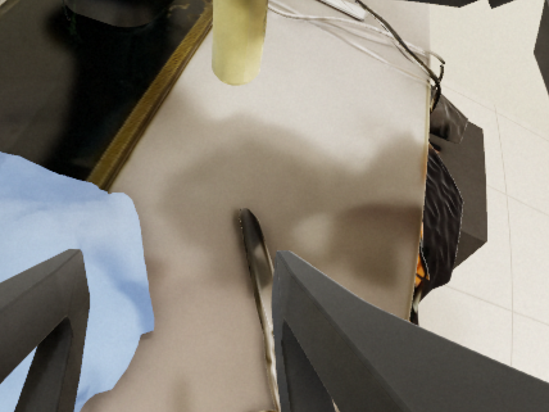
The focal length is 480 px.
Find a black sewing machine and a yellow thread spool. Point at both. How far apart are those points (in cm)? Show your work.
Black sewing machine: at (112, 16), depth ~ 38.8 cm
Yellow thread spool: at (235, 23), depth ~ 15.9 cm
Offset across the image ~ 12.0 cm
Depth offset = 38.8 - 15.9 = 22.9 cm
Straight-line distance = sqrt(offset across the image**2 + depth offset**2) = sqrt(12.0**2 + 22.9**2) = 25.9 cm
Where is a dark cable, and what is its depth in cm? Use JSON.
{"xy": [373, 14], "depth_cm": 41.0}
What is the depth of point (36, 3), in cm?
39.2
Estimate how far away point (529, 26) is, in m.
1.448
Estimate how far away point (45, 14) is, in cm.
38.4
